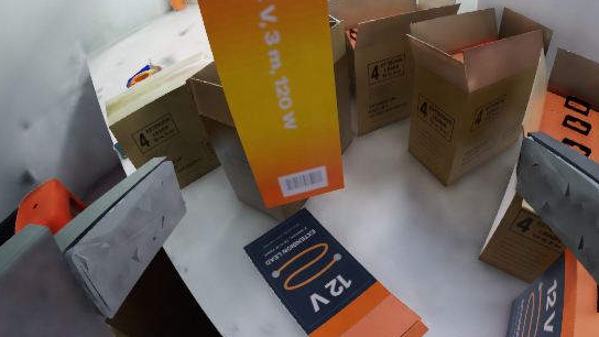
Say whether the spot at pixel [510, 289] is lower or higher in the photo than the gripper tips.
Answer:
lower
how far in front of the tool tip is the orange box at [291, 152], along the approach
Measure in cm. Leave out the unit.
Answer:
9.3
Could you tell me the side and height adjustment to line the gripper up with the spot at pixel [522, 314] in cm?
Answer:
right: 22.5, then down: 27.0
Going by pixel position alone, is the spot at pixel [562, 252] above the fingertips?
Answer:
no
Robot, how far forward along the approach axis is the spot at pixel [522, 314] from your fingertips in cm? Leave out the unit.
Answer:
14.7
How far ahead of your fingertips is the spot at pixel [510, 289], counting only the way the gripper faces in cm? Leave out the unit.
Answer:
21.5
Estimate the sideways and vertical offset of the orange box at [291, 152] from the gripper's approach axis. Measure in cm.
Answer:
left: 2.9, then down: 3.1
